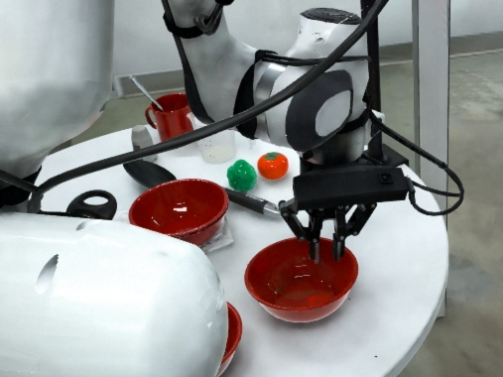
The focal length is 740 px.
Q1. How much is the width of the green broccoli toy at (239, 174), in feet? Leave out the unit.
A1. 0.2

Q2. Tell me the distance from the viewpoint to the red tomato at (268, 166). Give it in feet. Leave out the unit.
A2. 4.4

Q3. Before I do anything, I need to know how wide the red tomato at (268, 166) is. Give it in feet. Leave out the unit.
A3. 0.2

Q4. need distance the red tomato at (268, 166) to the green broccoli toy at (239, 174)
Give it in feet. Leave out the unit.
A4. 0.2

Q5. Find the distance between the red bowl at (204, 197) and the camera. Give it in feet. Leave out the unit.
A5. 4.1

